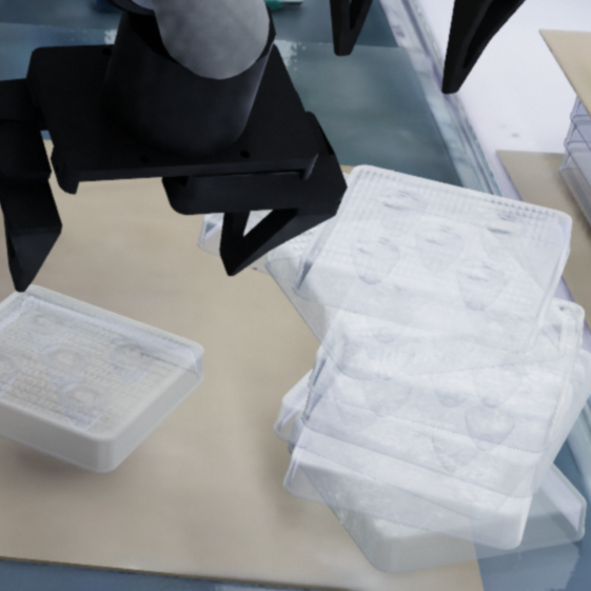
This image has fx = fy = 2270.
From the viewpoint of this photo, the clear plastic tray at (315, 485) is 0.96 meters away.
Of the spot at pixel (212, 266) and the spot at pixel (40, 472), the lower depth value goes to the spot at pixel (40, 472).
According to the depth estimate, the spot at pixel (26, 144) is 0.86 meters from the camera.
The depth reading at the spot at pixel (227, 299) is 1.14 meters.
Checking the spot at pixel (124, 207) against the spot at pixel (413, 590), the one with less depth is the spot at pixel (413, 590).
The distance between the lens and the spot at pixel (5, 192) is 0.85 meters.
